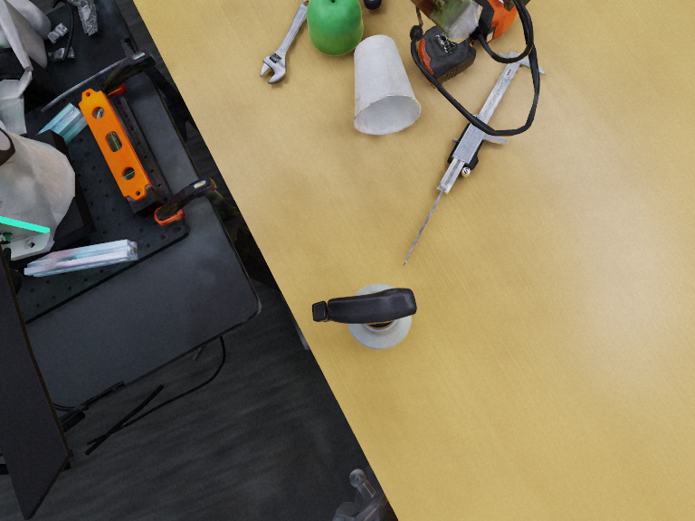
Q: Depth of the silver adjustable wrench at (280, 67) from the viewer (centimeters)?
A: Around 64.0 cm.
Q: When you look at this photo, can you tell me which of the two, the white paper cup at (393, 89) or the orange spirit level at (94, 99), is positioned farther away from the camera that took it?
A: Farther: the orange spirit level
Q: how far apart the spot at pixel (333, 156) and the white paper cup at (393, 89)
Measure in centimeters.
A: Somewhere around 12.6 cm.
